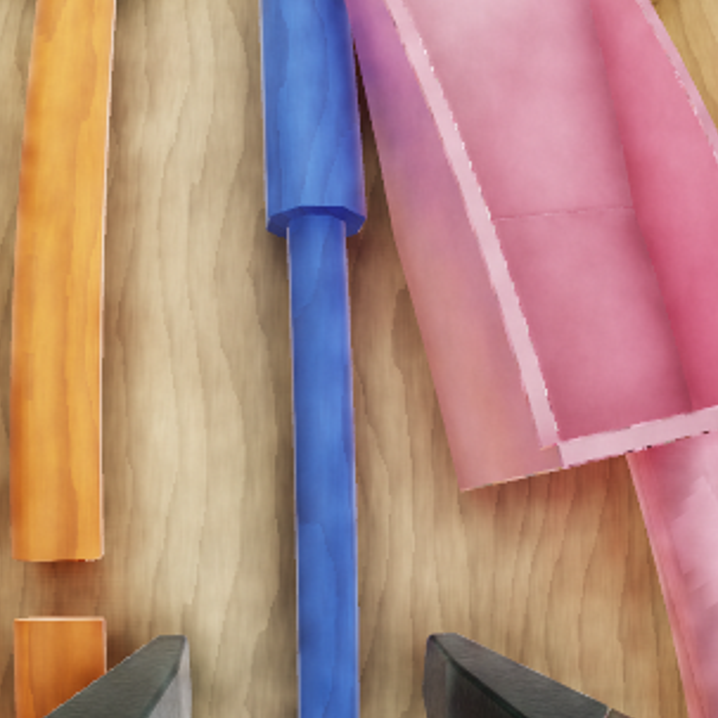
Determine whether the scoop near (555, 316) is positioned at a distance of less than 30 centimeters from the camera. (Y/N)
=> Y
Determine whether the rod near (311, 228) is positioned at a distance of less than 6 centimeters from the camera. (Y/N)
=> N
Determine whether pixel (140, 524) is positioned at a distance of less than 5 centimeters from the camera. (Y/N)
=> N
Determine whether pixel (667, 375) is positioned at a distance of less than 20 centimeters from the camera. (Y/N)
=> Y
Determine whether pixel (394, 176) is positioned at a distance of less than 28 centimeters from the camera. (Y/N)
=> Y
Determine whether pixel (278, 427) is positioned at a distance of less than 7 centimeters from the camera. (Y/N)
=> N
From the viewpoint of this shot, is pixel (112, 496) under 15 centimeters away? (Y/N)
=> Y
